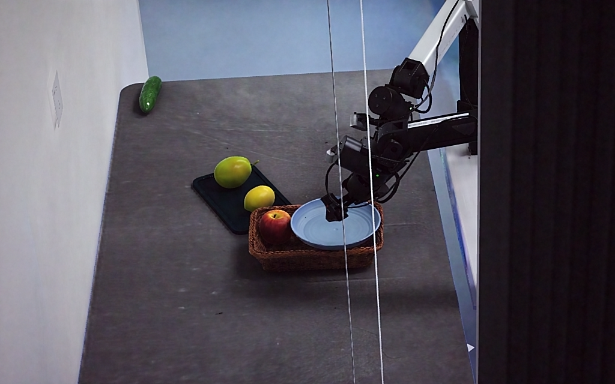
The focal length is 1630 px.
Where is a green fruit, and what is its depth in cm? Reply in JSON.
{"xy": [229, 171], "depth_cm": 379.8}
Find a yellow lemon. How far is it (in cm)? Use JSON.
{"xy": [264, 194], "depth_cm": 371.7}
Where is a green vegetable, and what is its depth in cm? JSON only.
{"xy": [155, 83], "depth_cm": 423.6}
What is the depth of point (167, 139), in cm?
406.1
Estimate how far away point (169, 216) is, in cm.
376.3
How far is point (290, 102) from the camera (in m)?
4.190
